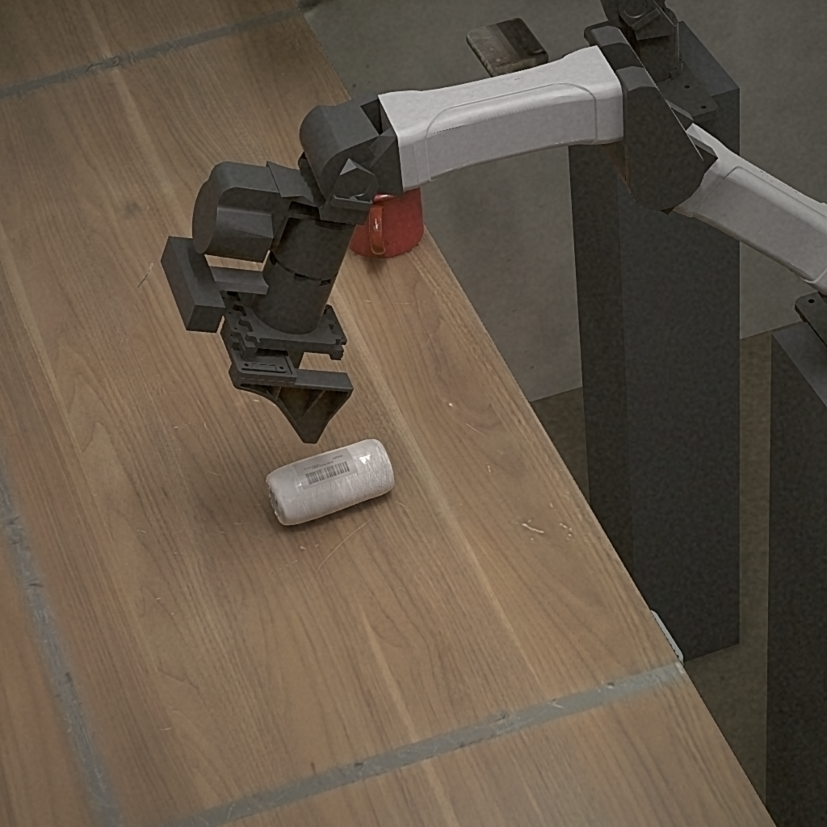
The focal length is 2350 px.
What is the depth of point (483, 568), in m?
1.96
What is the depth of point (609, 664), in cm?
186.9
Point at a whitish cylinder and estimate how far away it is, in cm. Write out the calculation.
Location: (334, 493)
Edge pixels: (270, 501), (390, 462)
Span in the image = sqrt((390 - 270)^2 + (501 - 462)^2) = 126 px
True span ≈ 10.9 cm
Depth = focal length * true span / span in the image = 2350 * 10.9 / 126 = 203.3 cm
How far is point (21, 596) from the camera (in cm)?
198.5
